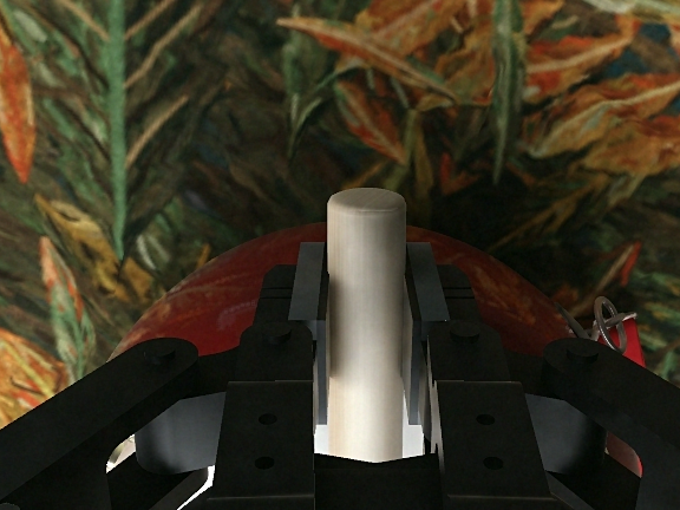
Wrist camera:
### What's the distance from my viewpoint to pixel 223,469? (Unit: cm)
Around 10.3 centimetres

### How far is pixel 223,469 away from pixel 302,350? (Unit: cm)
Around 3.7 centimetres

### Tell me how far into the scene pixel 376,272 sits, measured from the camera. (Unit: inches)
Around 6.3 inches

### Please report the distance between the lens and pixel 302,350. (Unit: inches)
Around 5.4 inches

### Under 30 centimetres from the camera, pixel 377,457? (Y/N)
Y

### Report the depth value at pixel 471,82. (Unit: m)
Around 0.295 metres

